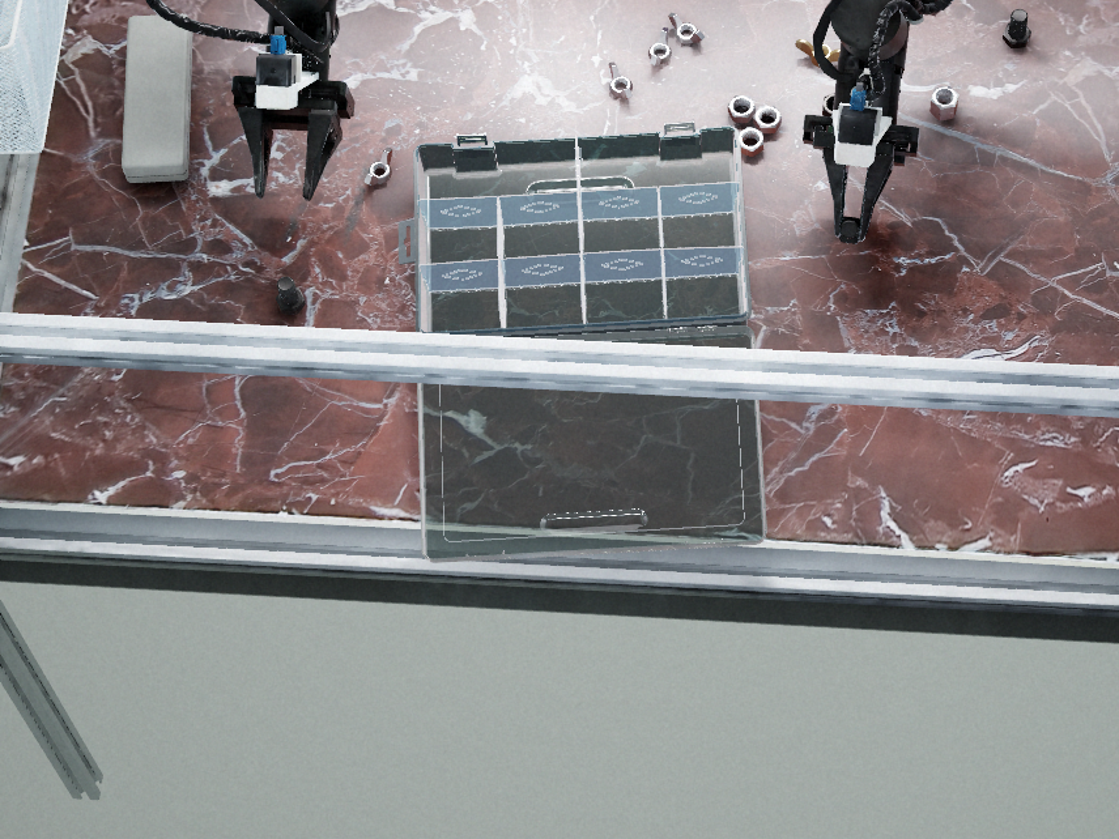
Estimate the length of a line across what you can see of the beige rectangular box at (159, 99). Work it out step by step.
Physical span ≈ 6.1 cm
Edges: (124, 98), (190, 100)
Apparent span = √((190 - 124)² + (100 - 98)²) = 66 px
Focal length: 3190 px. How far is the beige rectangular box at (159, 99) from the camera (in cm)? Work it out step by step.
Distance = focal length · physical span / apparent span = 3190 · 6.1 / 66 = 294.8 cm
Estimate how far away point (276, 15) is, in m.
2.768
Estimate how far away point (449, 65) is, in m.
3.004
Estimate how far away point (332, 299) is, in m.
2.894
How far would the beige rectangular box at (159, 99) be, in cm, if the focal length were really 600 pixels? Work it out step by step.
Distance = focal length · physical span / apparent span = 600 · 6.1 / 66 = 55.5 cm
